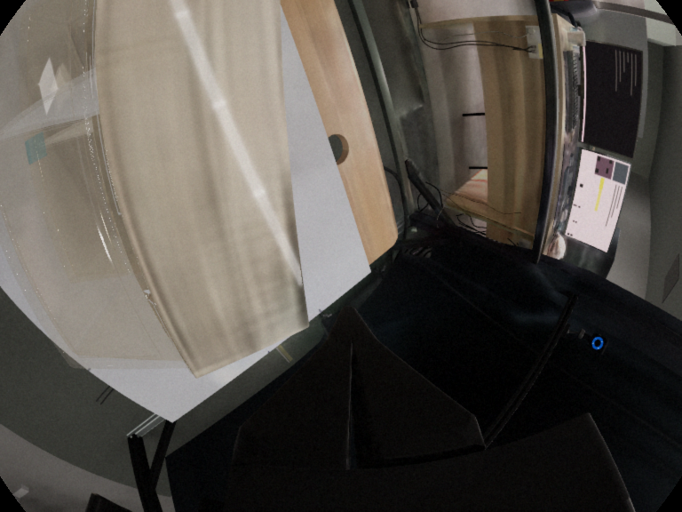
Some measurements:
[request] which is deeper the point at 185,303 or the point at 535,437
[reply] the point at 185,303
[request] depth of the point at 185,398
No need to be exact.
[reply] about 39 centimetres
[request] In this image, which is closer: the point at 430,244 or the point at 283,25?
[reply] the point at 283,25
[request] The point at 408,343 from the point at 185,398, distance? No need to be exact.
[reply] about 112 centimetres
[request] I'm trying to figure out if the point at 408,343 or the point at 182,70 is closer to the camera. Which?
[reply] the point at 182,70
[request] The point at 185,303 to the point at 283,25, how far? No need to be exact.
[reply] about 36 centimetres
